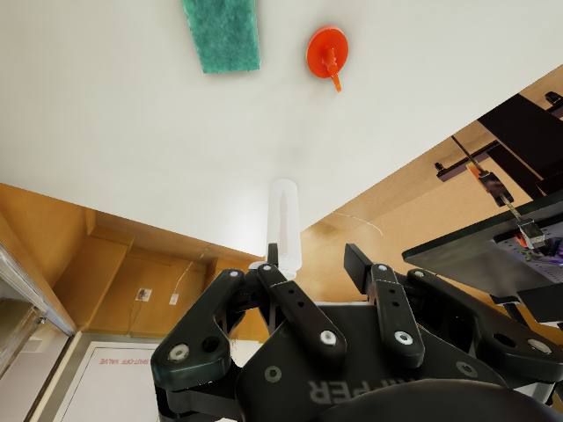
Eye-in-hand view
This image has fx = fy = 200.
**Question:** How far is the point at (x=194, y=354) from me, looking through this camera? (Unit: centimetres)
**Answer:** 6.4 cm

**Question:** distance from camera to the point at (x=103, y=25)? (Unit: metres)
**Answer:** 0.196 m

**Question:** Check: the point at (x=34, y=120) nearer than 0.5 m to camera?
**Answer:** yes

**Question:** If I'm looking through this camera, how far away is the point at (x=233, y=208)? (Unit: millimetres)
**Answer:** 431 mm

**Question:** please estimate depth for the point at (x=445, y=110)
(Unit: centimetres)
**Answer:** 26.2 cm

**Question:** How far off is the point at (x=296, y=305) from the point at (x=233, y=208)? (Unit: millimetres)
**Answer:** 368 mm

